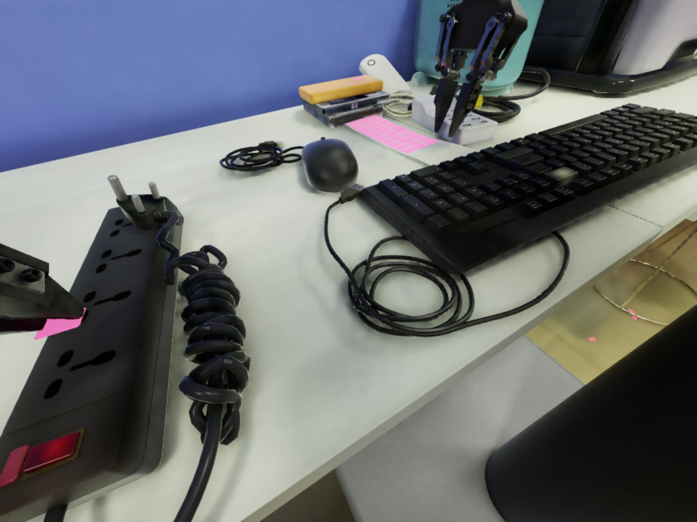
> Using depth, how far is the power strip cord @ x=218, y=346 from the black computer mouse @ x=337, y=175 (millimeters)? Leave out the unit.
211
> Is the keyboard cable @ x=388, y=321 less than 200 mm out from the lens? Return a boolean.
True
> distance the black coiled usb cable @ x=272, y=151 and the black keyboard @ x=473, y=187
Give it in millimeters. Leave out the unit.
263
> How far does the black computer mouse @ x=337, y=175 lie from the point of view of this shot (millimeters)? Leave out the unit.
292
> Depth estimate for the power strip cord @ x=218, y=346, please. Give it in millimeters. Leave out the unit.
143
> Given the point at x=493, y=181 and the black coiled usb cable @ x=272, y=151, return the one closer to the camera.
point at x=493, y=181
